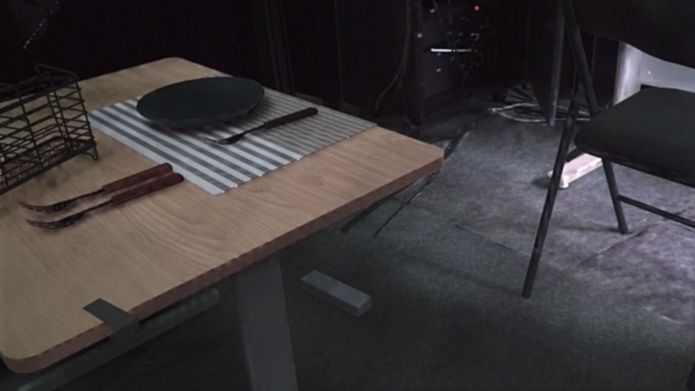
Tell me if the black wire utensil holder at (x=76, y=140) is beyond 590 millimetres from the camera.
yes
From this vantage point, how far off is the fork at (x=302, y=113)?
1070 millimetres
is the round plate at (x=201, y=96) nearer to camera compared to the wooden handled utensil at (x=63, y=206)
no
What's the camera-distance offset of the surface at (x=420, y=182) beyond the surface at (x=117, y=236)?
1381 millimetres
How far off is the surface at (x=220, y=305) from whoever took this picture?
1660 millimetres
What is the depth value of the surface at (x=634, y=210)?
1913 millimetres
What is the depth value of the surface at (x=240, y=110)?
1052 millimetres
